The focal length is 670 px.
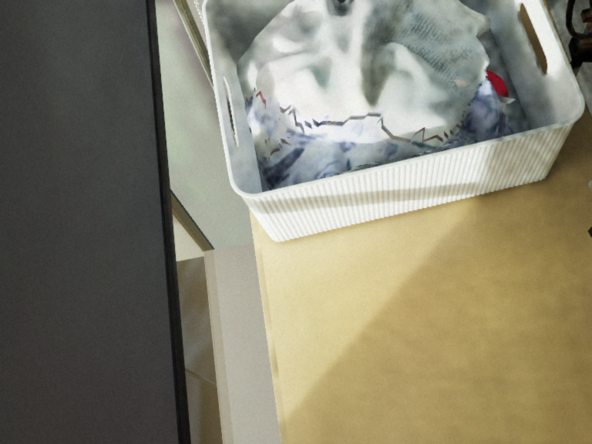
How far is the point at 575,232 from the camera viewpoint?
0.803 metres

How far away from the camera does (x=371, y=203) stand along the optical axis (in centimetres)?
79.0

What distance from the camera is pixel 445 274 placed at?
31.73 inches

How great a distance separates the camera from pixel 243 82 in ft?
2.782

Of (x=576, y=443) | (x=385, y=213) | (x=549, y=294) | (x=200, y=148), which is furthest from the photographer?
(x=200, y=148)

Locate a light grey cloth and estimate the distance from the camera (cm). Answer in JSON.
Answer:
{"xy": [360, 40], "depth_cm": 75.0}

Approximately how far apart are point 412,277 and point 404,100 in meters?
0.219

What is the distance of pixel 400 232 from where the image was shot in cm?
83.5

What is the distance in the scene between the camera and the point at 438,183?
77.2 centimetres

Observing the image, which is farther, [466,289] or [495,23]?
[495,23]

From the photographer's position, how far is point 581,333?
758 millimetres

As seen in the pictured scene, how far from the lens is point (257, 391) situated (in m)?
1.502

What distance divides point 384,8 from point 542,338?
428 mm

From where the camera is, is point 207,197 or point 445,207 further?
point 207,197

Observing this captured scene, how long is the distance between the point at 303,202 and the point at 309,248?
4.47 inches

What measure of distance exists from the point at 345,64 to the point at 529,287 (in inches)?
13.33

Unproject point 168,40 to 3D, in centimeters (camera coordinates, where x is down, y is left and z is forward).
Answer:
(-25.3, 17.8, 92.7)

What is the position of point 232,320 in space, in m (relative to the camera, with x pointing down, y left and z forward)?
(0.232, 0.150, 1.574)
